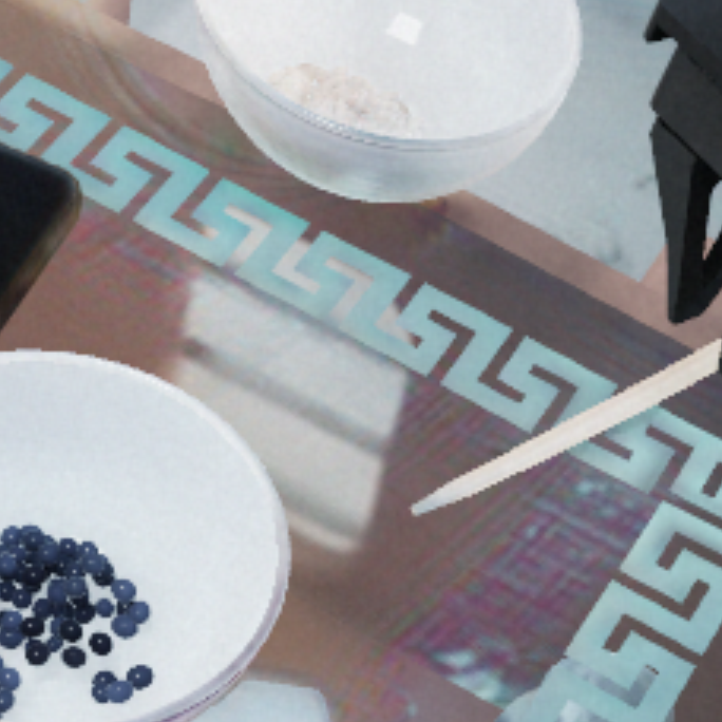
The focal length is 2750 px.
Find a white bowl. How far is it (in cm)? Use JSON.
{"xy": [283, 1], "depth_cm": 87.9}
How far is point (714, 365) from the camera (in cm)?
84.9
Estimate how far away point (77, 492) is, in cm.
74.1
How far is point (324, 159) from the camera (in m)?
0.809
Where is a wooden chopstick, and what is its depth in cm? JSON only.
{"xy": [596, 416], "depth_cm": 82.4}
